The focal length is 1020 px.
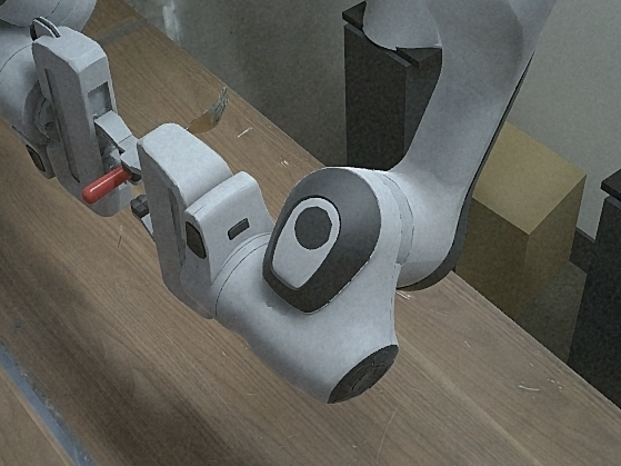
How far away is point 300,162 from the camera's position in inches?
52.88

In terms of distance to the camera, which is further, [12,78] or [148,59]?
[148,59]

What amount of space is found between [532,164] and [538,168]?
0.057ft

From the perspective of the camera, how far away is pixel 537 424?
104.9cm

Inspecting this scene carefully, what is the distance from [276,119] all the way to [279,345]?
1.479 m

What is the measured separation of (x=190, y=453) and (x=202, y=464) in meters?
0.019

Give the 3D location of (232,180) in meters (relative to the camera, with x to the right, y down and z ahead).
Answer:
(-0.062, -0.041, 0.811)

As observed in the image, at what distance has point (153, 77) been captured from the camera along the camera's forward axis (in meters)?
1.488

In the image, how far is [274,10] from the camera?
204.7cm

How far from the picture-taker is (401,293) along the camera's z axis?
1.179 meters

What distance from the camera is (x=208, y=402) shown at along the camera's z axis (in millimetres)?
1084

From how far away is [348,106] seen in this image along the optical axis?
5.452 ft

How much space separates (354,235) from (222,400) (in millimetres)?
401

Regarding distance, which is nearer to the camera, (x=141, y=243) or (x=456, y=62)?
(x=456, y=62)

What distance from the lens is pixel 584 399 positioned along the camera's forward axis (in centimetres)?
106.8

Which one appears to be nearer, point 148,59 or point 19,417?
point 19,417

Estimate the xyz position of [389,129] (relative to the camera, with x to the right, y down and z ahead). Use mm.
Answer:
(122, -160, 1596)
